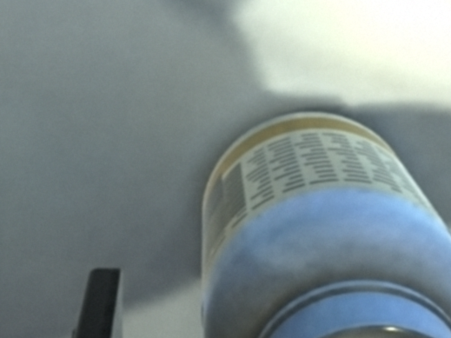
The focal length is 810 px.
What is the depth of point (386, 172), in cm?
17.0
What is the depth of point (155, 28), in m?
0.21
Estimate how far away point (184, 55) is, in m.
0.21
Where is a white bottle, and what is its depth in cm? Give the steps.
Location: (297, 209)
Edges: (201, 294), (449, 230)
Apparent span = √((449 - 201)² + (294 - 230)²) = 256 px
Real span ≈ 4.8 cm
Depth = focal length · real span / apparent span = 810 · 4.8 / 256 = 15.2 cm
